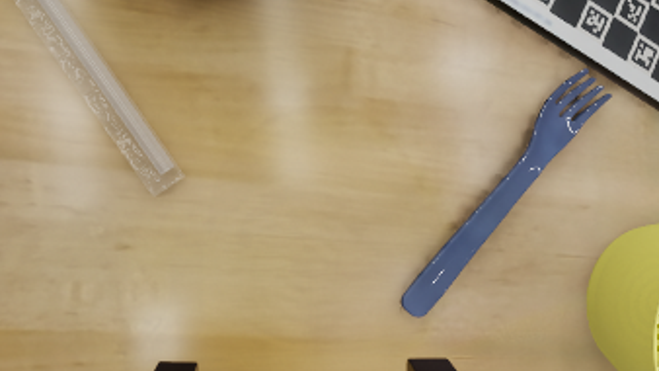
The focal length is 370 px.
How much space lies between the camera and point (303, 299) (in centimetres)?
20.4

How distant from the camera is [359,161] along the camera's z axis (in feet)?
0.675

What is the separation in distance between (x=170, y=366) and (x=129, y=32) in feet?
0.528

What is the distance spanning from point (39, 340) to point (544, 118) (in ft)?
0.966

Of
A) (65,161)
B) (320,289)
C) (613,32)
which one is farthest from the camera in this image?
(613,32)

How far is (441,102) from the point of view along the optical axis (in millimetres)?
218

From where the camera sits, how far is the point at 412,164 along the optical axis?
0.708 ft

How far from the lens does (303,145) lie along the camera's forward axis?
0.195m

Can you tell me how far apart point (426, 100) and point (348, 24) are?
0.062m

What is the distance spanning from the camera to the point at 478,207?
22.3 cm

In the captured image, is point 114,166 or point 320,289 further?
point 320,289

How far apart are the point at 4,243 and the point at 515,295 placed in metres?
0.277

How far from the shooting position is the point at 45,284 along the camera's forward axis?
16.2 cm

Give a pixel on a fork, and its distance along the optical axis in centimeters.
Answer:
[433, 282], 22.2 centimeters

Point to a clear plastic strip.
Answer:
[114, 108]

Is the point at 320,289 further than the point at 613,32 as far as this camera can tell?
No

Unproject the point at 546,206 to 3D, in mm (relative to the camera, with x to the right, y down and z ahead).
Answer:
(125, 9, 246)

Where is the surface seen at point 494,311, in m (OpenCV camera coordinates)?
(0.091, 0.071, 0.242)

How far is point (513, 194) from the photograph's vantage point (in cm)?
22.8
